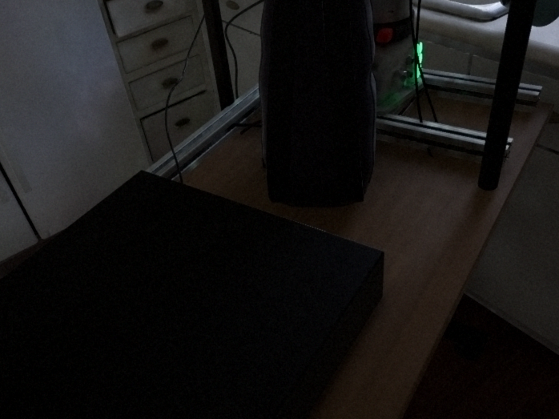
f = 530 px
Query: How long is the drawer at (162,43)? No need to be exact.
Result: I make the drawer at (162,43) about 0.3 meters.
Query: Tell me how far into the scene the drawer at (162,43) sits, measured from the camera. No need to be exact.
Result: I'd estimate 2.1 meters.
